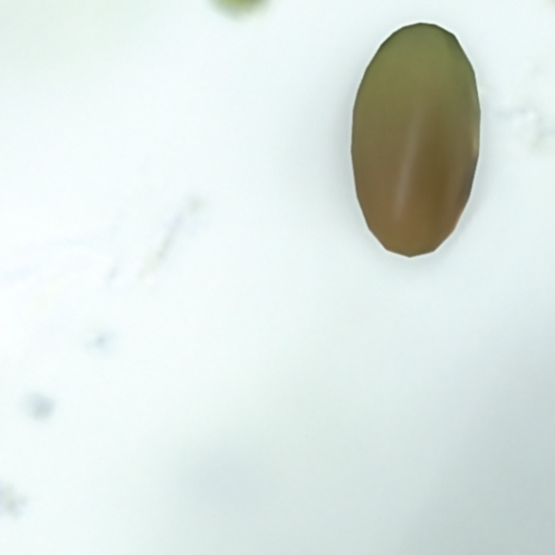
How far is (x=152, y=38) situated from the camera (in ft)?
0.441

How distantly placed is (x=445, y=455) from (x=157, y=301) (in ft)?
0.137

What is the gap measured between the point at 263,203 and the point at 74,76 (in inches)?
1.07

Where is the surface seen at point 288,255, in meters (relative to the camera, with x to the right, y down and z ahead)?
(0.001, -0.003, 0.141)

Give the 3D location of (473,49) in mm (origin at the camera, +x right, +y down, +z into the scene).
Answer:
(23, -26, 136)

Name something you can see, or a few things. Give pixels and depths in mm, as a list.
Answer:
- stray grape [434, 83]: 130 mm

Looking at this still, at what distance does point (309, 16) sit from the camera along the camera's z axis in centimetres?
13.4

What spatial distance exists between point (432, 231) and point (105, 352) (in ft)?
0.144

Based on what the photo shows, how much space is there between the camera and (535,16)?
0.135 meters

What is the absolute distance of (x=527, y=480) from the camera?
0.150 m

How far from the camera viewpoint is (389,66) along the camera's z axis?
132 millimetres

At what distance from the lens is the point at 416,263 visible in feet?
0.466

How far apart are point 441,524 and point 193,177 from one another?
5.6 centimetres

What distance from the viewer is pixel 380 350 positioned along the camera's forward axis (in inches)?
5.70

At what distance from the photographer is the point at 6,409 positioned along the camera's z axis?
146 millimetres
